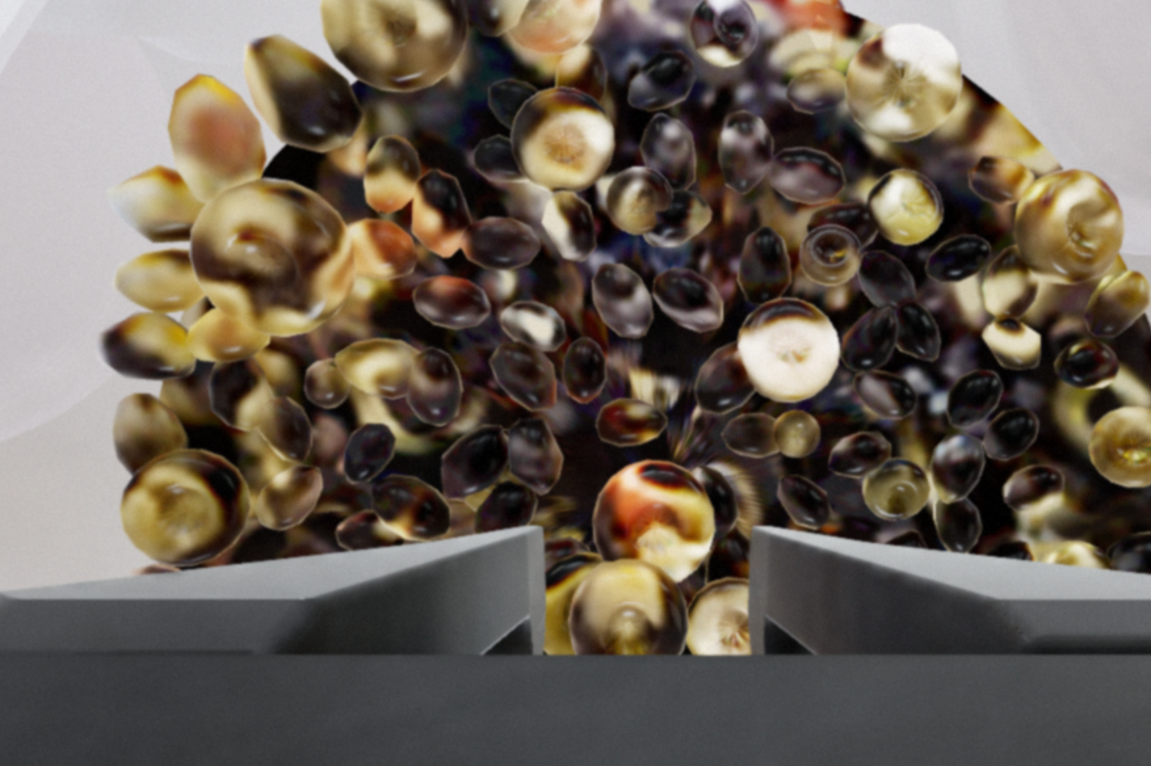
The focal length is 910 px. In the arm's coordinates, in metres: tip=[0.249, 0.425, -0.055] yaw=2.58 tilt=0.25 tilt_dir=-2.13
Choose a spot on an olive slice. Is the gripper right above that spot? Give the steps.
Olive slice: at (647, 524)
Going straight down, the gripper lands at: (647, 560)
Offset right in the image ≈ 0.000 m
Offset up in the image ≈ 0.004 m
Image right, in the arm's axes = (cos(yaw), sin(yaw)) = (cos(2.58), sin(2.58)) = (-0.846, 0.533)
Image up, in the arm's axes = (-sin(yaw), cos(yaw)) = (-0.533, -0.846)
Move = offset right × image right + offset up × image up = 0.000 × (-0.846, 0.533) + 0.004 × (-0.533, -0.846) = (-0.002, -0.003) m
Target = tip + move = (0.249, 0.425) + (-0.002, -0.003) = (0.247, 0.422) m
Length of the move = √((-0.002)² + (-0.003)²) = 0.004 m
Lined up (within 0.02 m)? 0.004 < 0.02, so yes
